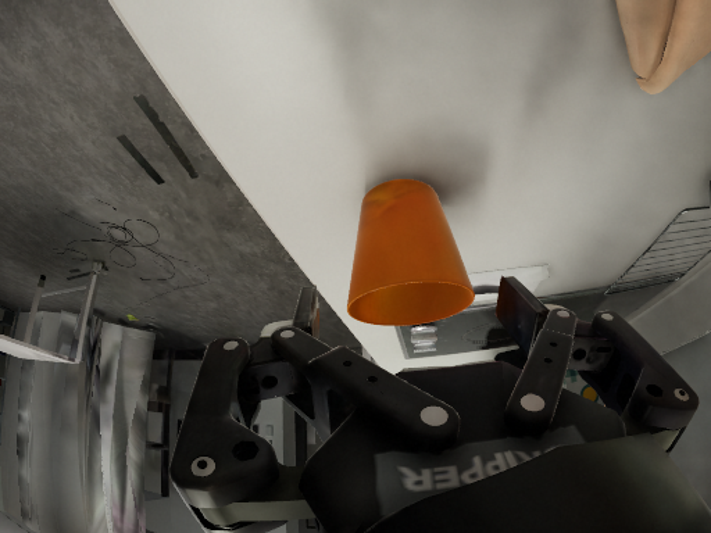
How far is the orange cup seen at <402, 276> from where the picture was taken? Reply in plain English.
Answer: The distance from the camera to the orange cup seen at <402, 276> is 184 mm.
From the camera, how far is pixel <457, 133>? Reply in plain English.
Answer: Along the camera's viewing axis, pixel <457, 133> is 192 mm out.
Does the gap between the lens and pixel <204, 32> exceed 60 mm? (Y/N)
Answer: Y
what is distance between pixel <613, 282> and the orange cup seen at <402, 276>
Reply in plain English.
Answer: The distance of pixel <613, 282> from the orange cup seen at <402, 276> is about 423 mm.
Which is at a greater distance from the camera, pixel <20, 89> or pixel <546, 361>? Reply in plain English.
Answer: Of pixel <20, 89> and pixel <546, 361>, the more remote from the camera is pixel <20, 89>.
